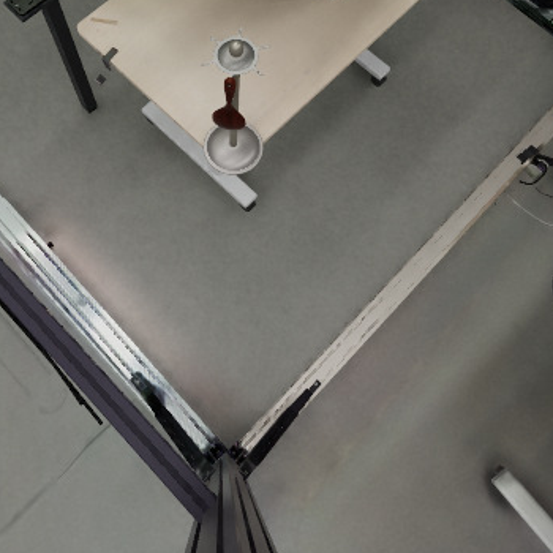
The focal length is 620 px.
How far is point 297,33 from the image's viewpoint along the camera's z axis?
1613 mm

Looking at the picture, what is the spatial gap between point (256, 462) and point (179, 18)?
3.946ft

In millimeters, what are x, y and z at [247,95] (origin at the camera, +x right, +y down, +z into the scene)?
(-76, -471, 1556)

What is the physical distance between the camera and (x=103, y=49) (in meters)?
1.55

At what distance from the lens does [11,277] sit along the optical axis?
1007 millimetres

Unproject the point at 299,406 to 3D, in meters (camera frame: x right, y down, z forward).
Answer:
(0.064, 0.379, 1.924)

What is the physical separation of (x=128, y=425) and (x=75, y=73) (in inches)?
53.43

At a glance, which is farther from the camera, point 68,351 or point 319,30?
point 319,30

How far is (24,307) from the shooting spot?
1.01 metres

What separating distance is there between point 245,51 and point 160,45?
0.54 m

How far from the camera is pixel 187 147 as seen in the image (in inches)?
81.73

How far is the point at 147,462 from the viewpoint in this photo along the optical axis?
37.77 inches

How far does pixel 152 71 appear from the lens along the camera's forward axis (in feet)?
5.08

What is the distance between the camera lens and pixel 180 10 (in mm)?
1601

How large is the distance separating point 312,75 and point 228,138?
298mm
